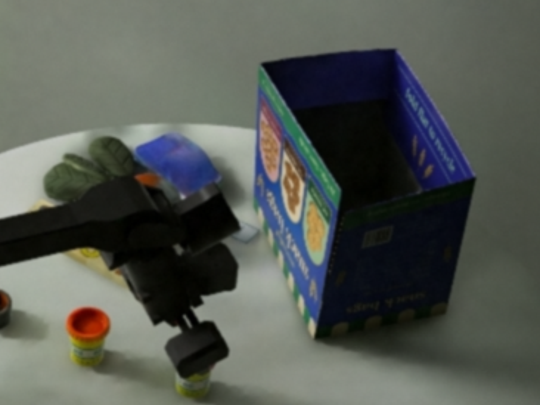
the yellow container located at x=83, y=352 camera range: 11.0ft
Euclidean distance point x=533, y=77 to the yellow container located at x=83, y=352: 2.6ft
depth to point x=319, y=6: 12.6ft
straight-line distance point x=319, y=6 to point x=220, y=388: 2.3ft
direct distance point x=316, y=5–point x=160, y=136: 1.0ft
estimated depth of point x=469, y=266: 11.6ft
